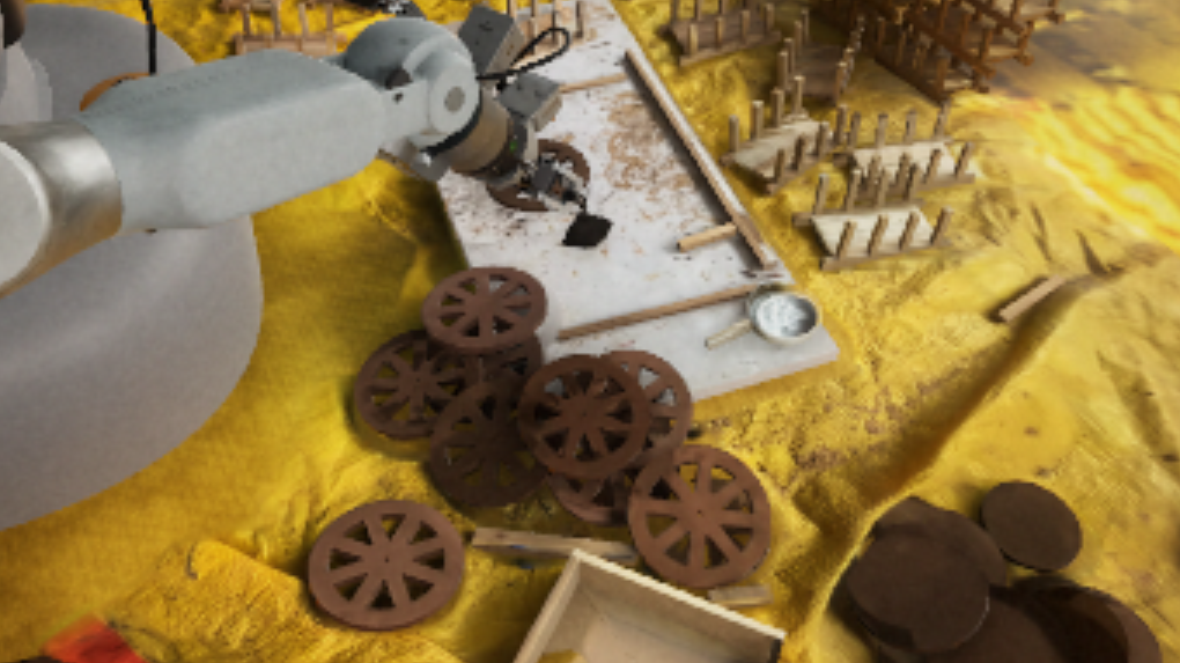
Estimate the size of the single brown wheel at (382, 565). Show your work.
Real size ≈ 13.1 cm
Edge pixels: (309, 565), (464, 565)
Size in pixels = 464 - 309 = 155 px
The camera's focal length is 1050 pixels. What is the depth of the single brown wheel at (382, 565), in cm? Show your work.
Depth = focal length * real size / size in pixels = 1050 * 13.1 / 155 = 88.7 cm
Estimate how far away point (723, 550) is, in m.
0.933
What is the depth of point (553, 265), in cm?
117.8
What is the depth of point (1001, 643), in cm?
87.5
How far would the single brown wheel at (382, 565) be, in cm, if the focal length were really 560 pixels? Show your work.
Depth = focal length * real size / size in pixels = 560 * 13.1 / 155 = 47.3 cm
